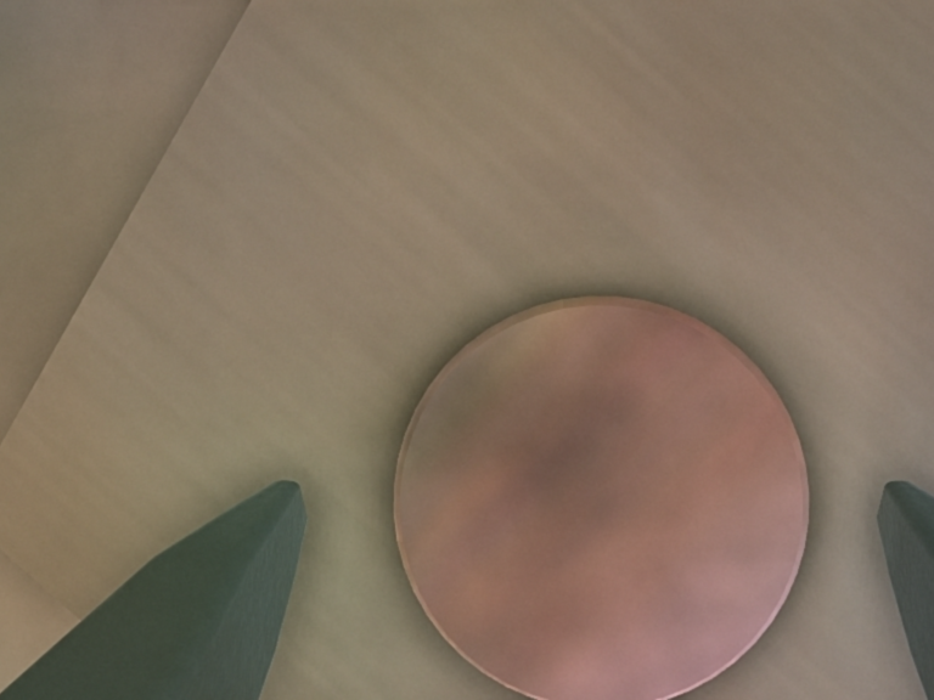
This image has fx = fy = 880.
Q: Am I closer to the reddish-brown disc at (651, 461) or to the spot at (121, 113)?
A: reddish-brown disc at (651, 461)
